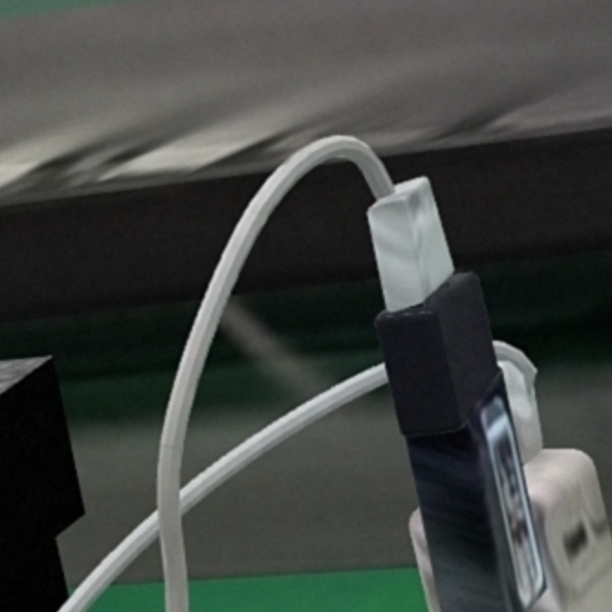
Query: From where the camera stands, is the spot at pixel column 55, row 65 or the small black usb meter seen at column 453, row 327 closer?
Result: the small black usb meter seen at column 453, row 327
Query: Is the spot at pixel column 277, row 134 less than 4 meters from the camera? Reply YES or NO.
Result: YES
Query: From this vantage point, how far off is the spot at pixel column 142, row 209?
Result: 1.56 meters
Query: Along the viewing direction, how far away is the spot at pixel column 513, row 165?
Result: 1.52 meters
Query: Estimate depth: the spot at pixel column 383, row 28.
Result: 1.74 meters
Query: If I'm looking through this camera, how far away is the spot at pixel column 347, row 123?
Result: 1.60 meters
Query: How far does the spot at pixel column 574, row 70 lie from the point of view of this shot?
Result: 1.61 meters
